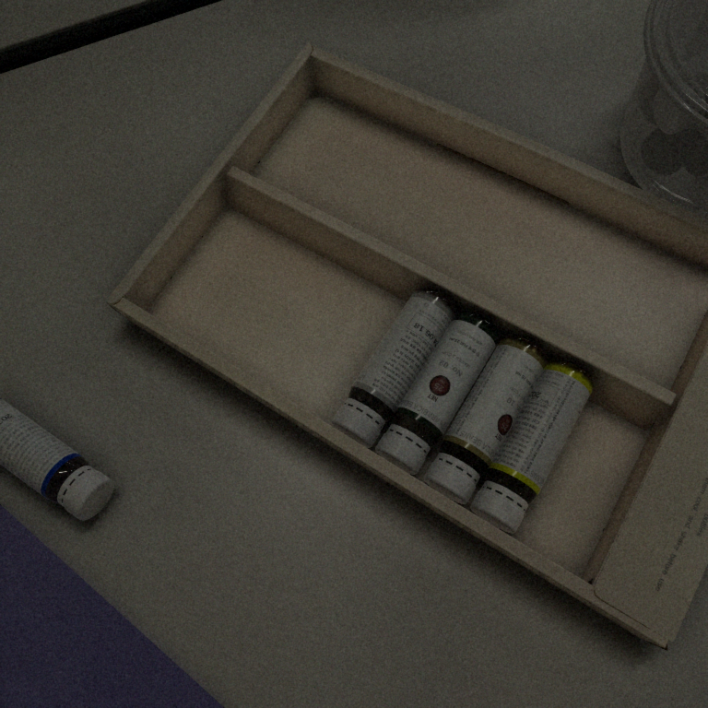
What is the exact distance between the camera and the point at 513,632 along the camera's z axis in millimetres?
287

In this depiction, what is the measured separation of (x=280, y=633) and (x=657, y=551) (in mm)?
162

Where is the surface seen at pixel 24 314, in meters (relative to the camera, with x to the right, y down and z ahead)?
(-0.174, -0.021, 0.354)

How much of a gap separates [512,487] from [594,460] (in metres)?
0.050

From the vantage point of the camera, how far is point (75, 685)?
11.40 inches

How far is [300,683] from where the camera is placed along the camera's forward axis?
0.939ft

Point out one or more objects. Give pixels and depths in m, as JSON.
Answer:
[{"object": "white bottle", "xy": [489, 409], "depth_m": 0.294}]

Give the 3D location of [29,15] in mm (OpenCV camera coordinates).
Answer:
(-205, -214, 424)

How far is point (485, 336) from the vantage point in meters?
0.307

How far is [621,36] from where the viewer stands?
38.9cm

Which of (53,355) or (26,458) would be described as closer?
(26,458)

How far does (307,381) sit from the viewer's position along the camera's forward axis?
12.96 inches

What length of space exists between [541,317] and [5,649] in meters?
0.291

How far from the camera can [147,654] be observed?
292 mm

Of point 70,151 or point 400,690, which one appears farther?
point 70,151

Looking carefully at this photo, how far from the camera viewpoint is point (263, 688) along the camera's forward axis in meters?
0.287

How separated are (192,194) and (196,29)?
14.0cm

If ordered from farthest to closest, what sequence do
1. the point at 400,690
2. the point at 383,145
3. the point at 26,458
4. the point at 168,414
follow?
the point at 383,145 > the point at 168,414 > the point at 26,458 > the point at 400,690
